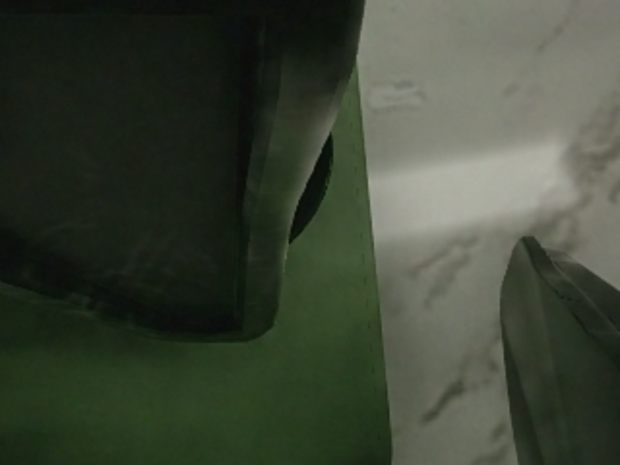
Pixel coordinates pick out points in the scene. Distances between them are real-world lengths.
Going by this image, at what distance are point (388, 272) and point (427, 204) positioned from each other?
0.041ft

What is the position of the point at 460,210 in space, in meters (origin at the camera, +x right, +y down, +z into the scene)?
(0.021, -0.003, 0.190)

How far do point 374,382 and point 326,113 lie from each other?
9.0 centimetres

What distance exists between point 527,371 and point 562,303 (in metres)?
0.019

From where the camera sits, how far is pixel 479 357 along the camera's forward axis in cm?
17.9

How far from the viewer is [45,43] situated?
0.083 meters

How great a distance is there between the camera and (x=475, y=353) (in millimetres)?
179

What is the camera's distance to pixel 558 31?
20.6 centimetres

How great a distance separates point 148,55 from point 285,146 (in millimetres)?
23

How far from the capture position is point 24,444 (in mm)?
139

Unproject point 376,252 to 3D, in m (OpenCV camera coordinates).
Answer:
(0.009, 0.003, 0.186)

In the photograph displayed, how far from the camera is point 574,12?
0.208 meters

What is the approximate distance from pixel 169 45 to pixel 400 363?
10.1 cm

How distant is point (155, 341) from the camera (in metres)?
0.145

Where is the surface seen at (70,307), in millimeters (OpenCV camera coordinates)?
(-21, 6, 114)

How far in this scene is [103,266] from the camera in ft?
0.368

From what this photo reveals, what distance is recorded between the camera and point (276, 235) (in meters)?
0.097
